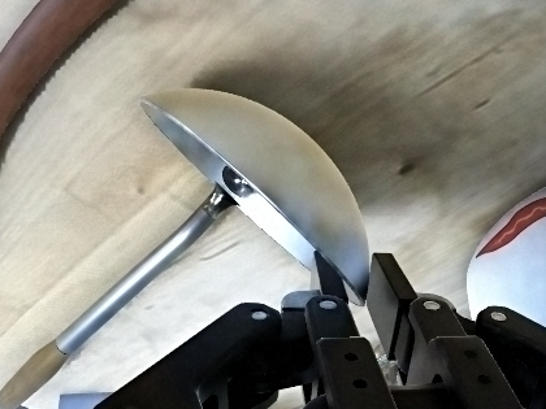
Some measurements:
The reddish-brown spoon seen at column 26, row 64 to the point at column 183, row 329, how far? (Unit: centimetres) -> 18.9 centimeters.
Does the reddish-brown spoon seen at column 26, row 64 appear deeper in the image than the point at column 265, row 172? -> Yep.
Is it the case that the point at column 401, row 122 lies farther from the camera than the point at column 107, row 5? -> Yep.
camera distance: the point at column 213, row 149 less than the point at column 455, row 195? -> Yep.
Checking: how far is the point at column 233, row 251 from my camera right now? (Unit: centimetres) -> 24.4 centimeters.
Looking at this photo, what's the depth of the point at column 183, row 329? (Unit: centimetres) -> 29.1 centimeters.
